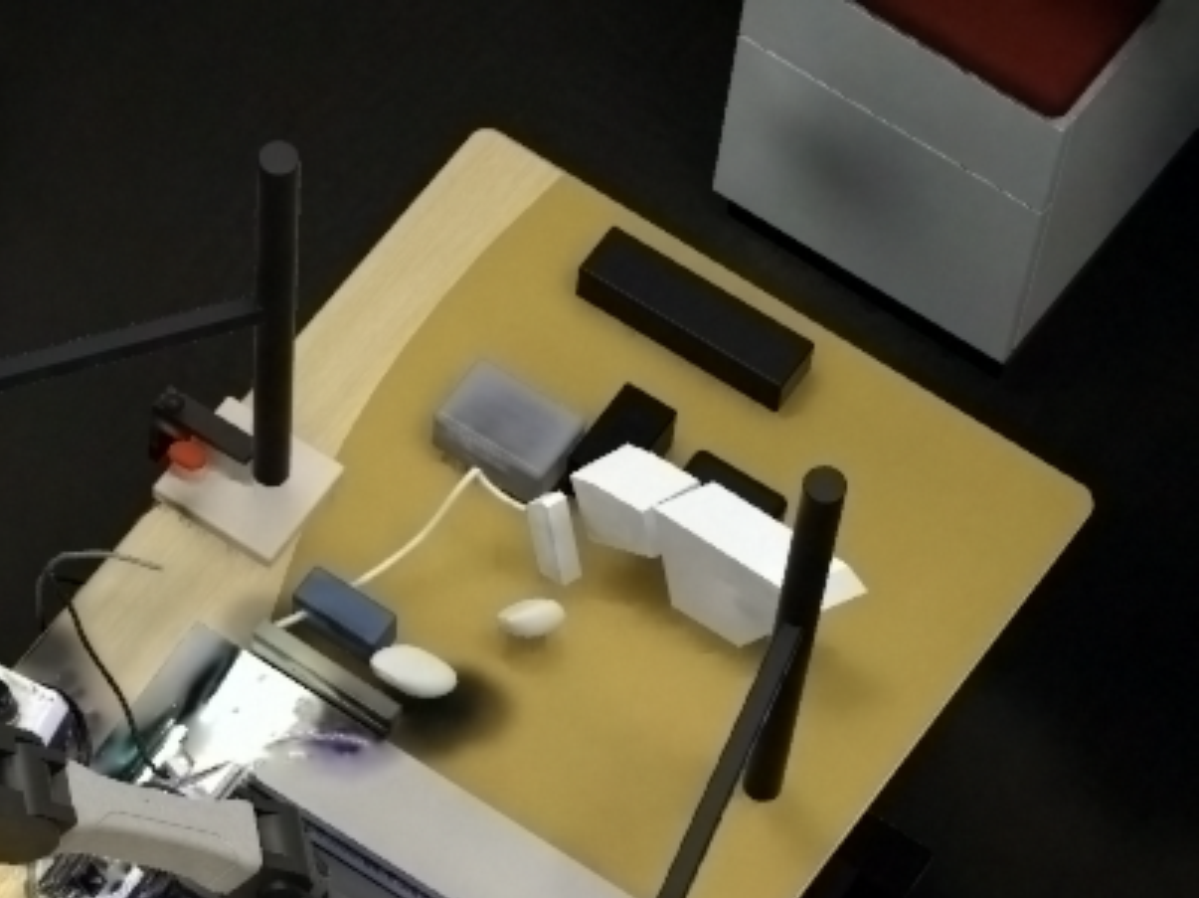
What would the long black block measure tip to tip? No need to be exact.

0.2 m

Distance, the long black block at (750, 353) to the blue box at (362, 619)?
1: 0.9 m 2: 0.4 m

2

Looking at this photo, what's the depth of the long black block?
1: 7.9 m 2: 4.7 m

2

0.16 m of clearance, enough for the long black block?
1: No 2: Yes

2

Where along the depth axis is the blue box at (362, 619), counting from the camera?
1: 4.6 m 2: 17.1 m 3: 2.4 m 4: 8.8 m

1

